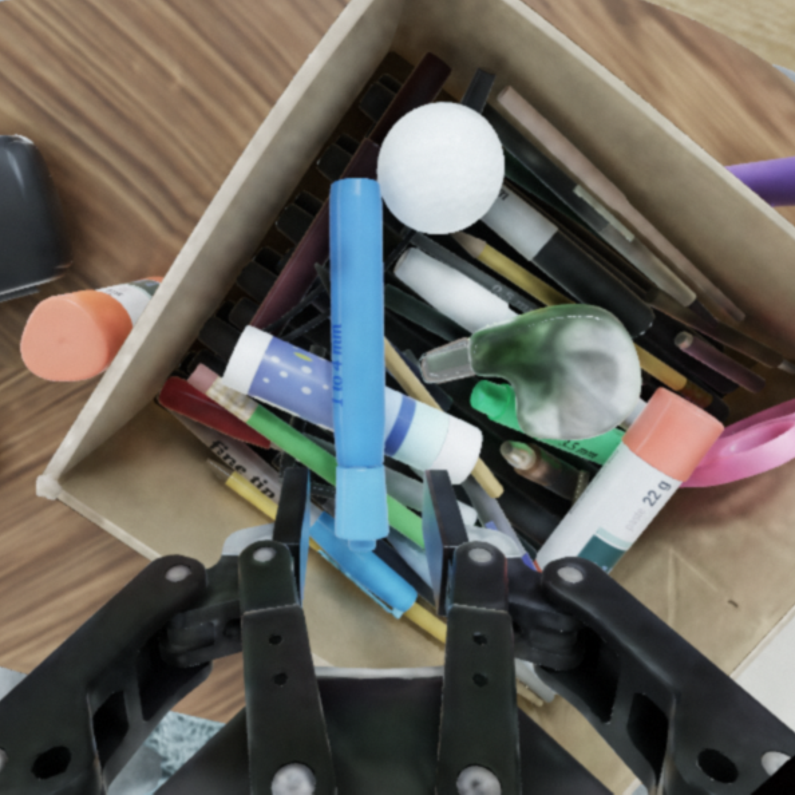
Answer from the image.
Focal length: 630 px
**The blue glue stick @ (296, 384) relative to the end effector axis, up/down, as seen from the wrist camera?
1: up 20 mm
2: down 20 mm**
1

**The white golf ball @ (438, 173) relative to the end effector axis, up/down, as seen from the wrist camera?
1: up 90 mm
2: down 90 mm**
1

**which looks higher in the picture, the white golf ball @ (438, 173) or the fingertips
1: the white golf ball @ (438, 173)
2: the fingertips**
1

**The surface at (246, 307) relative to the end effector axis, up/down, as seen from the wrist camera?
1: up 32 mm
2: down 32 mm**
1

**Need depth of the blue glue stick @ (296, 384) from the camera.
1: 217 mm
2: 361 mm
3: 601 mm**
1

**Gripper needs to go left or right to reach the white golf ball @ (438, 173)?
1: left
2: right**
2

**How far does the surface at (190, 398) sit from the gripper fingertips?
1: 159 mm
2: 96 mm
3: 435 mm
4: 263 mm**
2

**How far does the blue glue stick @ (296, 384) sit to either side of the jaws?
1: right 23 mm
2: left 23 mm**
2

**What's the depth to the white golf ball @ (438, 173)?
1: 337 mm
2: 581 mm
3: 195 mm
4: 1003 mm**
3

